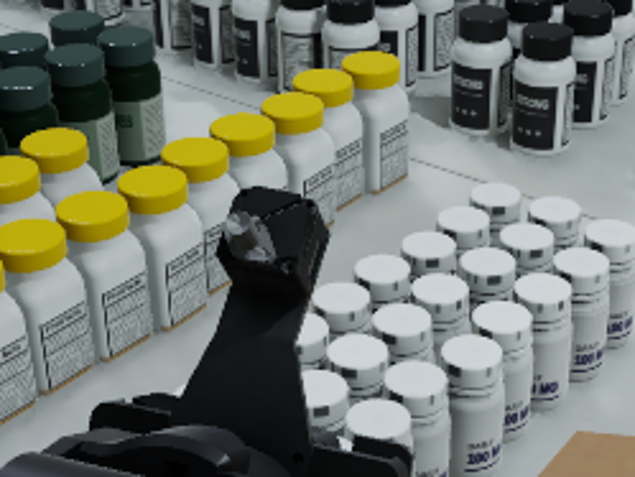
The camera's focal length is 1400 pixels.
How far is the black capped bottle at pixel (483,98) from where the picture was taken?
The depth is 1.156m.
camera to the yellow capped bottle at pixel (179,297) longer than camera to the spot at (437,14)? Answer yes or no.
No.
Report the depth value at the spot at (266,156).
Depth: 0.967m.
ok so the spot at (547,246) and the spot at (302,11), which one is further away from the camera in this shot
Probably the spot at (302,11).
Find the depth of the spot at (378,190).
It's roughly 1.083m from the lens.
